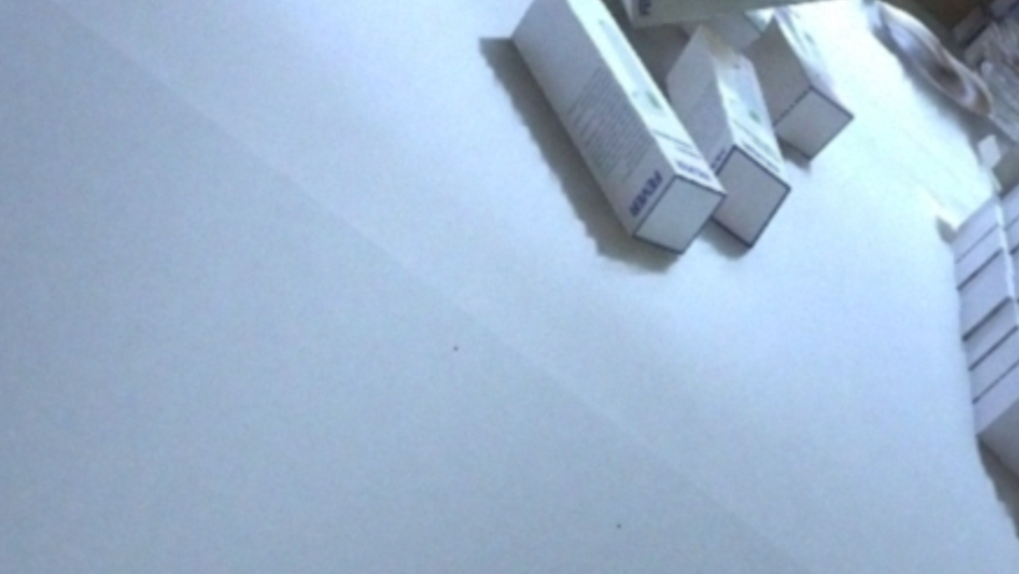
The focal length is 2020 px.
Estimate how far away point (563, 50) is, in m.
1.08
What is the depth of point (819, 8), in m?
1.74
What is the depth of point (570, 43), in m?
1.08
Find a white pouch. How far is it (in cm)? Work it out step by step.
Position in the image: (905, 24)
Edges: (874, 3), (990, 114)
Span in the image = sqrt((990 - 874)^2 + (114 - 3)^2) = 161 px
True span: about 14.8 cm
Distance from the camera = focal length * true span / span in the image = 2020 * 14.8 / 161 = 185.7 cm
